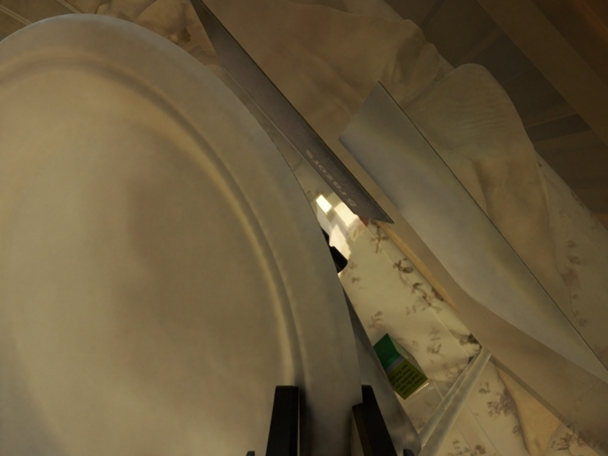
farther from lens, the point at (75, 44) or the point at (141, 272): the point at (141, 272)
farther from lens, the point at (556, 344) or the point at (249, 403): the point at (556, 344)
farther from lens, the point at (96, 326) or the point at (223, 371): the point at (96, 326)
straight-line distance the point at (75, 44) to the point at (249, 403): 5.5 inches
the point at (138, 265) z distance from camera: 4.5 inches
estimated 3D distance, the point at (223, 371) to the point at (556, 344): 5.9 inches
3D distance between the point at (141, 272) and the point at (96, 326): 1.8 inches
